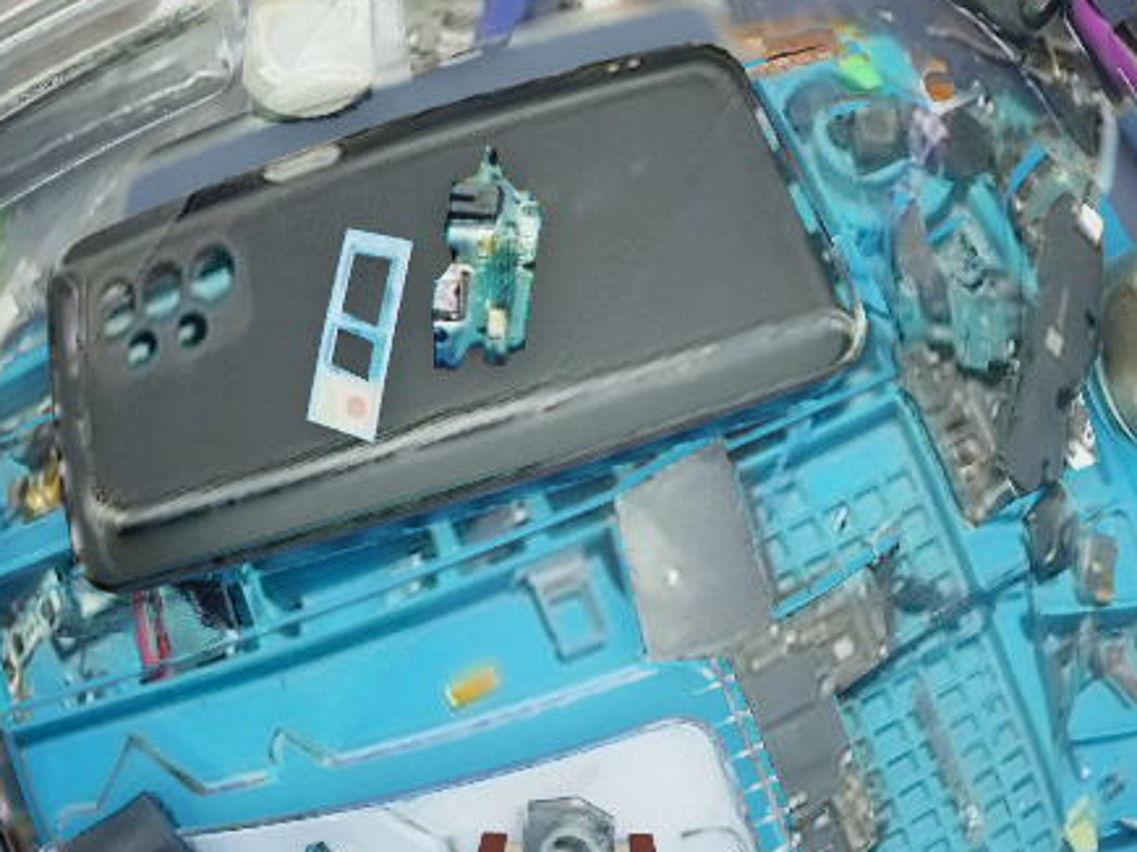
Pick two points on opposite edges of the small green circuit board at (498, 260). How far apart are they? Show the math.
Actual size: about 1.7 cm
Edges: (452, 255), (535, 265)
Size in the image = sqrt((535 - 452)^2 + (265 - 255)^2) = 84 px
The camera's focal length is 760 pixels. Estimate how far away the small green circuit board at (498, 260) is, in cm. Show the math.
Distance from the camera = focal length * actual size / size in the image = 760 * 1.7 / 84 = 15.4 cm
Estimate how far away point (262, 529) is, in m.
0.14
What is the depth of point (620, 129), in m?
0.16
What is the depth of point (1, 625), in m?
0.14
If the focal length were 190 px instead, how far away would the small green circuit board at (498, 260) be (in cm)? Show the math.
Distance from the camera = focal length * actual size / size in the image = 190 * 1.7 / 84 = 3.8 cm
